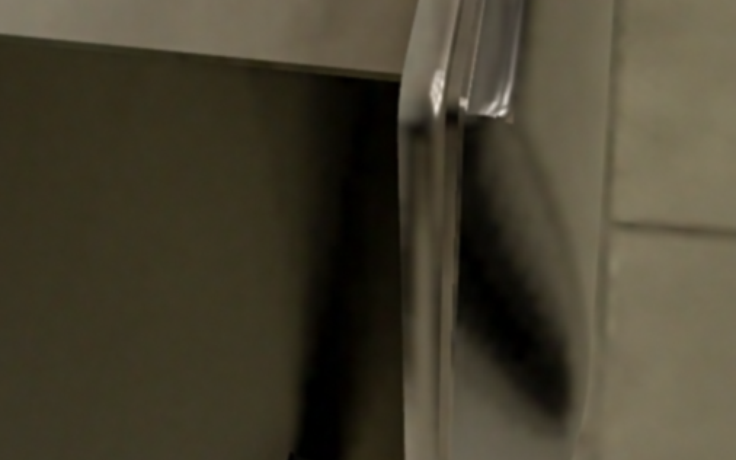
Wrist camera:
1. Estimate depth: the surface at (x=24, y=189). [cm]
11.9
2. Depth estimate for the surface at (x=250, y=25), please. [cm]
10.7
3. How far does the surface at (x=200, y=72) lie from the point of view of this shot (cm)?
10.3
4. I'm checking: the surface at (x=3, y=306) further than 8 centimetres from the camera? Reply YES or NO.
YES
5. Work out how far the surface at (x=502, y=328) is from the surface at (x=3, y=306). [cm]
5.8
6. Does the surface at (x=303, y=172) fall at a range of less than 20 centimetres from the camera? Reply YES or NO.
YES
